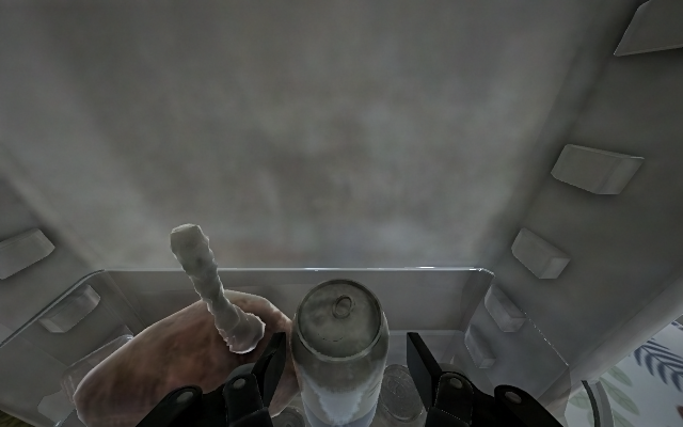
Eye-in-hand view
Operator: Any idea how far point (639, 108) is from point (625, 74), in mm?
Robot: 19 mm.
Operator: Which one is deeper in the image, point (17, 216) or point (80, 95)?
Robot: Point (17, 216).
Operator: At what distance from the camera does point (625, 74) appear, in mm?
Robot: 101 mm.
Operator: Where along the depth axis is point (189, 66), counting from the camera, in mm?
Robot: 114 mm.
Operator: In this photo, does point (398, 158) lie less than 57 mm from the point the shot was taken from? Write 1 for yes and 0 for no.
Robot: 0
